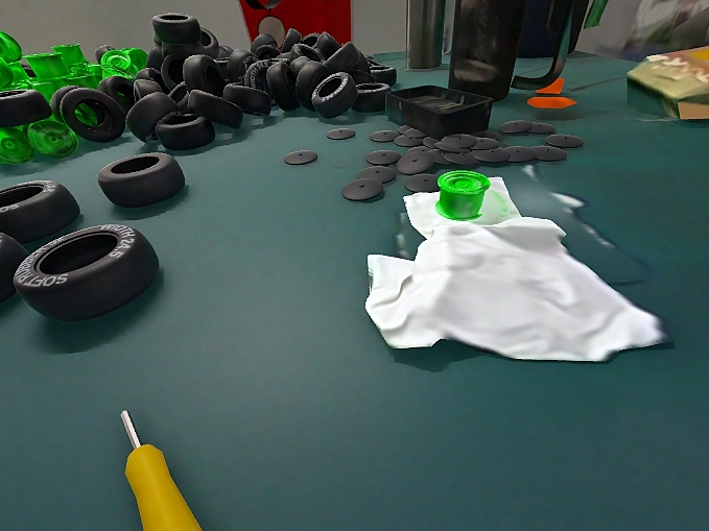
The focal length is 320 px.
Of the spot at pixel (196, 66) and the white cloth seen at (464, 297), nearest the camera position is the white cloth seen at (464, 297).
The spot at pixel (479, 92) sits 345 mm from the camera.
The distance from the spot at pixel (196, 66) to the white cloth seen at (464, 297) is 352 mm.
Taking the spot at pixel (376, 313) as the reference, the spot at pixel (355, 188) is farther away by 86 mm.
